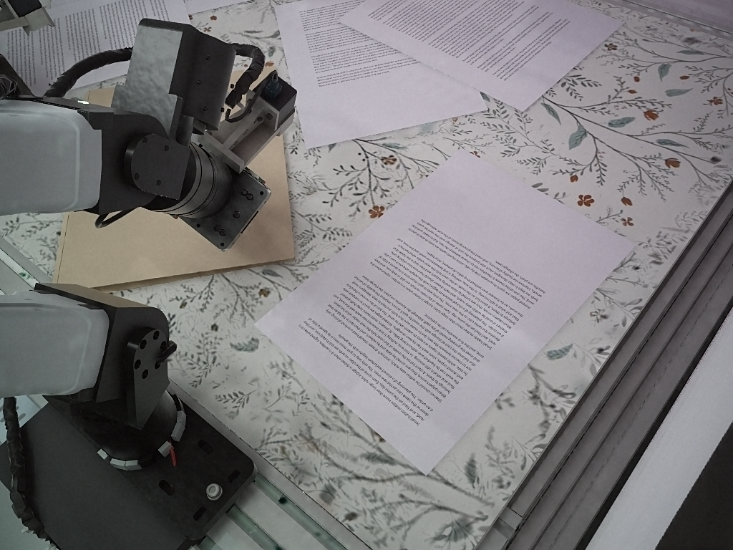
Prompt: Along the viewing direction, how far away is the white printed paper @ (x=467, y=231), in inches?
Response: It's about 25.9 inches away.

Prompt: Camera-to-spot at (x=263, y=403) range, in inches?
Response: About 22.5 inches from the camera.

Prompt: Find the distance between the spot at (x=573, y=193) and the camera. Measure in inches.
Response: 26.6 inches from the camera.

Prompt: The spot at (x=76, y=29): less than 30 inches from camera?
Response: No

